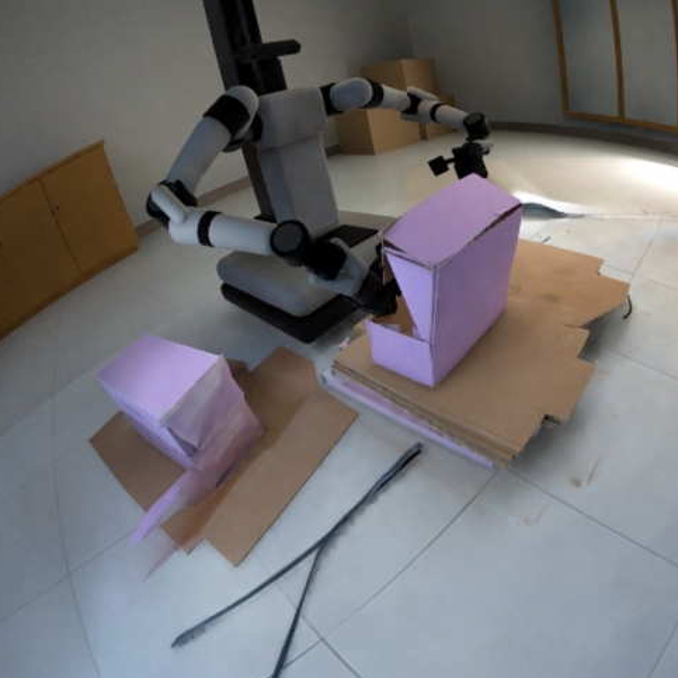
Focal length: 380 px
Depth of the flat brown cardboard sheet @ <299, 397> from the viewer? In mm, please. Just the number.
836
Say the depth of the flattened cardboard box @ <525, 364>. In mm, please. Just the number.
638
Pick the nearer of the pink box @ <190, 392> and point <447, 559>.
point <447, 559>
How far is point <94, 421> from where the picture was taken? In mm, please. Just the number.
947
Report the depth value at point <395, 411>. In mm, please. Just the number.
710
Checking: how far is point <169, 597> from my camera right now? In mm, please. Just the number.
507
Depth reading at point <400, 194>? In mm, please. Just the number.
1895
